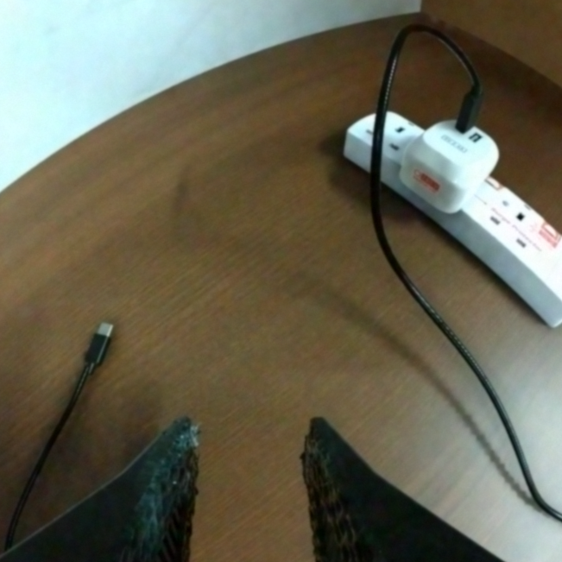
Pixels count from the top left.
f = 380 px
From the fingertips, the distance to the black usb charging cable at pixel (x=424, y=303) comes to 12 cm.
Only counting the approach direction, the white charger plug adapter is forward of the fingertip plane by 13 cm.
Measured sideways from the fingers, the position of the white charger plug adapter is 11 cm to the right.
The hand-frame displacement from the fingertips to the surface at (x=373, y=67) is 13 cm to the right, 16 cm up and 35 cm forward.
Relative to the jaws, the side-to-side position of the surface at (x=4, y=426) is 15 cm to the left.
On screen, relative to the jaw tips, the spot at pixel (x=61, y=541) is lower.
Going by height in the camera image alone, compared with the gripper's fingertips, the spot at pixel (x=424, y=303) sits higher.
